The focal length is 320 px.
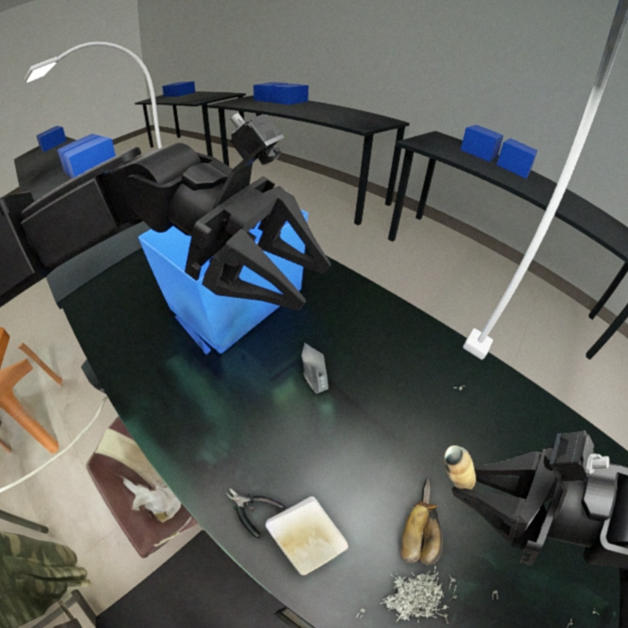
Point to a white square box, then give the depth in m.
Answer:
(326, 542), 0.330 m

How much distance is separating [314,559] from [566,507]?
11.52 inches

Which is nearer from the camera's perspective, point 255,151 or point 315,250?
point 255,151

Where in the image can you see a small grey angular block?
(318, 375)

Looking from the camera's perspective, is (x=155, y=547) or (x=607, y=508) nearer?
(x=607, y=508)

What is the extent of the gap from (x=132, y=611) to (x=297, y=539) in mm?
733

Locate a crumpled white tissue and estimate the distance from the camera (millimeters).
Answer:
(154,503), 487 millimeters

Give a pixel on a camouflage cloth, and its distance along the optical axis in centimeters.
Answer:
(43, 558), 45.6 centimeters

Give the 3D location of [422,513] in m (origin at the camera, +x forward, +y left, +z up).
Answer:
(0.364, -0.150, -0.273)

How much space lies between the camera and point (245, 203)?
0.250 m

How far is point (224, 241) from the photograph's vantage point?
0.294 metres

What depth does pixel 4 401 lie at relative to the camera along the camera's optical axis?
32.02 inches

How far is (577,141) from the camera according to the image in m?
0.269

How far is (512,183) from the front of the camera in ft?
4.215

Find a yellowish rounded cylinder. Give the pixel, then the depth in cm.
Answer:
[463,475], 22.6 cm

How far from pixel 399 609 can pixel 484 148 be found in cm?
195.3

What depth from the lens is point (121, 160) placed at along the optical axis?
254 mm

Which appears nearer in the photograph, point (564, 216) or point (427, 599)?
point (427, 599)

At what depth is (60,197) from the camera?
0.774ft

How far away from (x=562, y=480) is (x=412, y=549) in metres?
0.272

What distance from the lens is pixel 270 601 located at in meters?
0.583

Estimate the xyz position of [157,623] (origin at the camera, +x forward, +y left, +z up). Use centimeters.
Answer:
(49.0, 42.2, -82.8)
